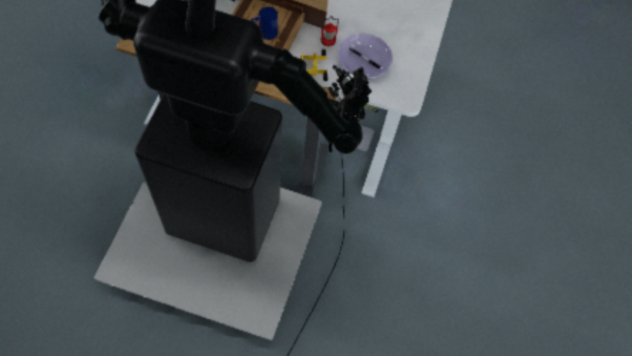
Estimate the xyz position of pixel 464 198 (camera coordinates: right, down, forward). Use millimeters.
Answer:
(671, 93, 2985)

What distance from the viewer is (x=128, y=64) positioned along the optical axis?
3188mm

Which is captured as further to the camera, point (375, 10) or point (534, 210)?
point (534, 210)

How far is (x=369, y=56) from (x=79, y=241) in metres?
1.417

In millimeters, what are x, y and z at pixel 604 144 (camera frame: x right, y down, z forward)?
(1389, -161, 3156)

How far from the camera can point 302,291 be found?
2755 mm

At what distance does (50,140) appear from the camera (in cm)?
298.9

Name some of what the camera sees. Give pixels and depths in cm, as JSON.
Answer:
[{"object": "purple plate", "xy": [352, 63], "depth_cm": 238.7}, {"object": "blue mug", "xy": [271, 23], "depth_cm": 227.3}]

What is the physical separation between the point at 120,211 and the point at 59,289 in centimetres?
39.2

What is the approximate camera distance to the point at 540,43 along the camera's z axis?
11.165ft

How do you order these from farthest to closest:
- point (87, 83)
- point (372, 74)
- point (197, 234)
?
point (87, 83) > point (197, 234) > point (372, 74)

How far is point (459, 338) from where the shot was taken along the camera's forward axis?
2.707m

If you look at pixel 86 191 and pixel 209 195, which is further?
pixel 86 191

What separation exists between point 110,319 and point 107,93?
1.060 meters

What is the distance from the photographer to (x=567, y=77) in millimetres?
3318

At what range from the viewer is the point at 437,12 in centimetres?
252.3

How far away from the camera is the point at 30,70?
3.140 m

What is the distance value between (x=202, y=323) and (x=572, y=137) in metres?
1.918
